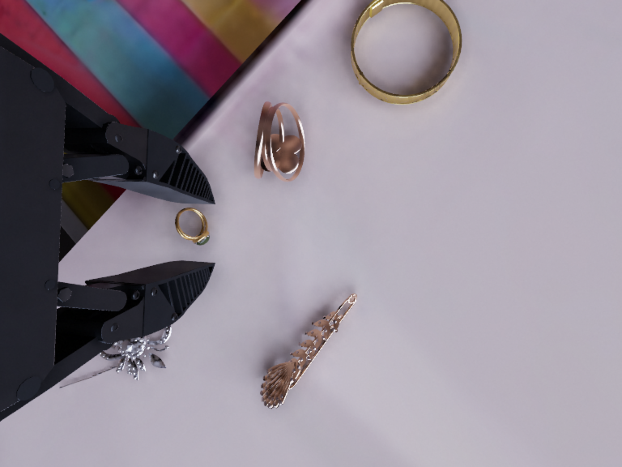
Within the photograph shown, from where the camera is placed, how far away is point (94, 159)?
93mm

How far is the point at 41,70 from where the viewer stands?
6.4cm

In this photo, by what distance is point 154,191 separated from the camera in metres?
0.144

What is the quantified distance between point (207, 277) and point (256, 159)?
0.077m

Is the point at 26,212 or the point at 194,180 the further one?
the point at 194,180

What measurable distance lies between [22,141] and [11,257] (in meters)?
0.025

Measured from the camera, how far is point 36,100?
64mm

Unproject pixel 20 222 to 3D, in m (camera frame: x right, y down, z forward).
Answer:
(-0.064, -0.002, 0.062)

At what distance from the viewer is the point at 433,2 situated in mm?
162

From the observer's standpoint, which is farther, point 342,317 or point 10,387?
point 342,317

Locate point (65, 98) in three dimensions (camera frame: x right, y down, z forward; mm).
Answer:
(-75, -41, 85)

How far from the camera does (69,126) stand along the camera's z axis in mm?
99

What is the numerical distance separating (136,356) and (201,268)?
0.276ft

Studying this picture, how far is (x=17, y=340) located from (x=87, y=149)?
0.070 m

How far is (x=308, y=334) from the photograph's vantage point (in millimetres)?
175

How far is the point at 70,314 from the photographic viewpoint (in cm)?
10.2
